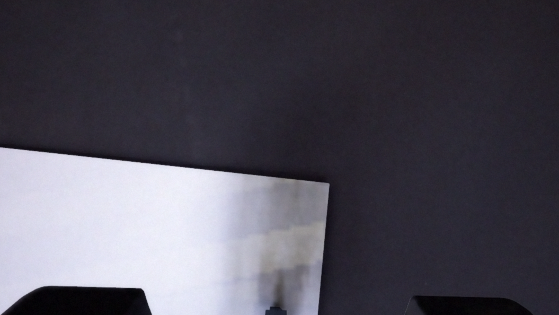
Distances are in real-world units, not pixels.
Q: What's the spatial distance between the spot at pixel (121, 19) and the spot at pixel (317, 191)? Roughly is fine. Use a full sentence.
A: The real-world distance between the spot at pixel (121, 19) and the spot at pixel (317, 191) is approximately 7 inches.
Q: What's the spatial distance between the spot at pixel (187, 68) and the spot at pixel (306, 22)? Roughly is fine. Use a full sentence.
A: The real-world distance between the spot at pixel (187, 68) and the spot at pixel (306, 22) is approximately 4 inches.
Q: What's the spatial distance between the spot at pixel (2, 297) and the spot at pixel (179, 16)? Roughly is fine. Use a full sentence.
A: The real-world distance between the spot at pixel (2, 297) and the spot at pixel (179, 16) is approximately 8 inches.
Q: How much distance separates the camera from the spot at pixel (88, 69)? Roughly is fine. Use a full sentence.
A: The spot at pixel (88, 69) has a depth from the camera of 8 inches.
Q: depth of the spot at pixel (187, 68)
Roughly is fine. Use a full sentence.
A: The photo places the spot at pixel (187, 68) at a depth of 8 inches.
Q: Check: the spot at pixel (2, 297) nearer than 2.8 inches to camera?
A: No.
